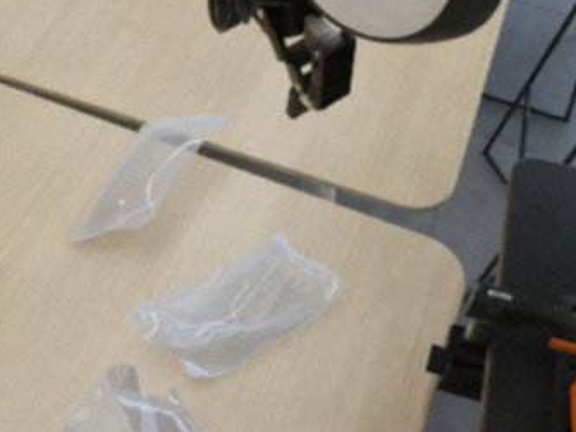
The z-distance from the camera to pixel (573, 388) is 586 mm.
From the viewpoint of this photo, the clear plastic packaging at pixel (212, 314) is 709 mm away.
In camera coordinates, the single air pillow at pixel (145, 190) has a depth of 747 mm.
